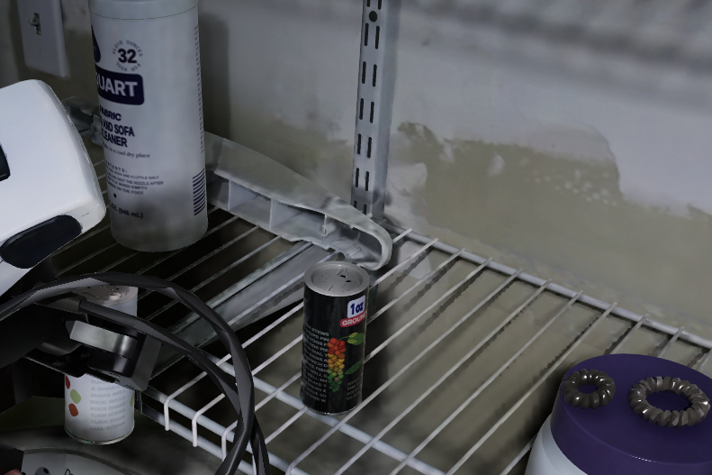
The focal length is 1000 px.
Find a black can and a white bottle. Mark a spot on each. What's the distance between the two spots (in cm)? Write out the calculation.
Black can: at (346, 308), depth ≈ 59.4 cm
White bottle: at (131, 53), depth ≈ 72.4 cm
Offset in the image plane ≈ 22.8 cm
Depth offset = 72.4 − 59.4 = 13.0 cm
Distance = √(offset in the image plane² + depth offset²) = √(22.8² + 13.0²) = 26.2 cm
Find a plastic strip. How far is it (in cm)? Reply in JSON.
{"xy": [238, 170], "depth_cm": 86.8}
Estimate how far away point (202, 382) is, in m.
1.179
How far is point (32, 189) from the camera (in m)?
0.369
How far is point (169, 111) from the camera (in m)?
0.749
